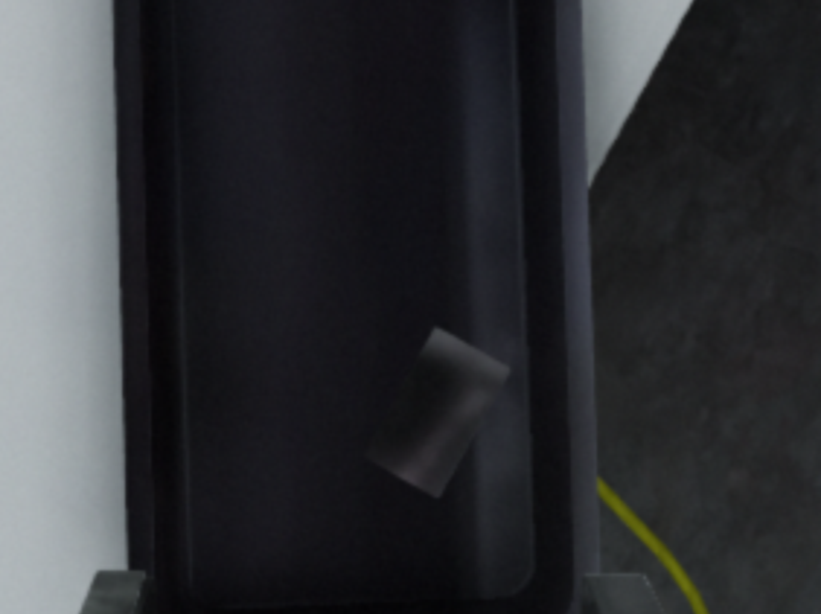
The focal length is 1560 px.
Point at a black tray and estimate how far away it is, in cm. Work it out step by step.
Position in the image: (330, 53)
Edge pixels: (119, 222), (587, 209)
Apparent size = √((587 − 119)² + (222 − 209)²) = 468 px
Actual size ≈ 12.0 cm
Distance = focal length × actual size ÷ apparent size = 1560 × 12.0 ÷ 468 = 40.0 cm
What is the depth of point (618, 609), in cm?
17.4
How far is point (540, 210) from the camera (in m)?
0.414
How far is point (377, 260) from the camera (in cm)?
42.3
